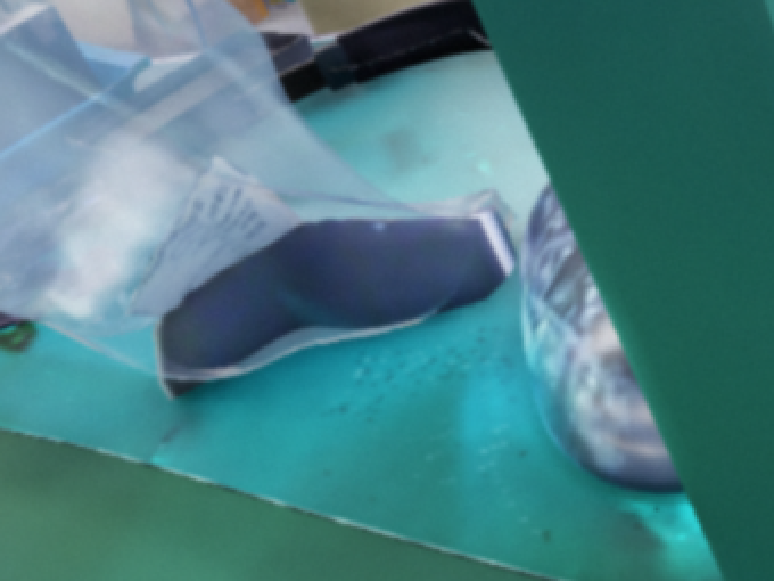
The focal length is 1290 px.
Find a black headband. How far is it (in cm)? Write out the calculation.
Location: (410, 28)
Opposite edges: (373, 20), (388, 75)
Apparent span = √((388 − 373)² + (75 − 20)²) = 57 px
Actual span ≈ 3.4 cm
Distance from the camera = focal length × actual span ÷ apparent span = 1290 × 3.4 ÷ 57 = 76.9 cm
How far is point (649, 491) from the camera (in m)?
0.365
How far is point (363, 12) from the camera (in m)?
1.197
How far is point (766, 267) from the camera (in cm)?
17.9
